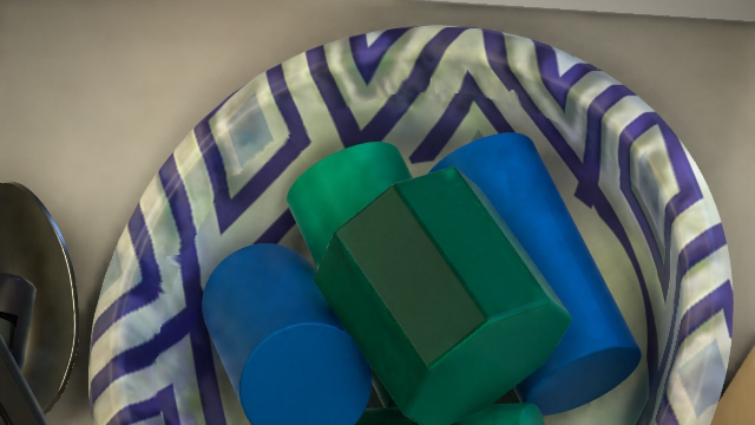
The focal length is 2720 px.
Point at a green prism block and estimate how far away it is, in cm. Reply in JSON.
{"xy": [452, 275], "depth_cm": 57.3}
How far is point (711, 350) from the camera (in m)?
0.588
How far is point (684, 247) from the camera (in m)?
0.597
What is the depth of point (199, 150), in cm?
64.2
